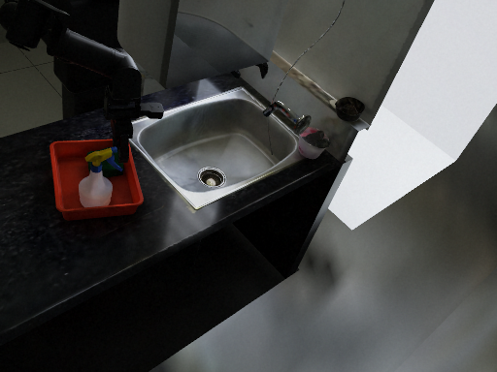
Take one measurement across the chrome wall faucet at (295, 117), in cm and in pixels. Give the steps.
Real size: about 12.6 cm
Edge pixels: (277, 100), (306, 128)
Apparent size = sqrt((306 - 277)^2 + (128 - 100)^2) = 40 px
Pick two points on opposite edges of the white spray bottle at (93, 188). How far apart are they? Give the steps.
Real size: about 9.4 cm
Edge pixels: (78, 188), (112, 188)
Apparent size = 112 - 78 = 34 px
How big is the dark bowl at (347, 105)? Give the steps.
Real size: about 11.1 cm
Edge pixels: (335, 102), (361, 115)
Apparent size = sqrt((361 - 335)^2 + (115 - 102)^2) = 29 px
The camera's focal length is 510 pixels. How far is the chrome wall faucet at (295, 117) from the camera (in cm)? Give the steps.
Depth = focal length * real size / apparent size = 510 * 12.6 / 40 = 160.7 cm
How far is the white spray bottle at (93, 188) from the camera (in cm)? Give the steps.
Depth = focal length * real size / apparent size = 510 * 9.4 / 34 = 141.0 cm
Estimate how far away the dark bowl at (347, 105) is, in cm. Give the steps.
Depth = focal length * real size / apparent size = 510 * 11.1 / 29 = 195.2 cm
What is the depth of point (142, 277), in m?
2.322
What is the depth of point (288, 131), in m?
2.024
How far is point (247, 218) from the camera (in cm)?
255.9
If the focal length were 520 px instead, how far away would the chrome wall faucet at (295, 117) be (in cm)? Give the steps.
Depth = focal length * real size / apparent size = 520 * 12.6 / 40 = 163.8 cm
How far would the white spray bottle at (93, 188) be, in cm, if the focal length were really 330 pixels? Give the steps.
Depth = focal length * real size / apparent size = 330 * 9.4 / 34 = 91.2 cm
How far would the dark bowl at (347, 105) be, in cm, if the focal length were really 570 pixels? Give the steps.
Depth = focal length * real size / apparent size = 570 * 11.1 / 29 = 218.2 cm
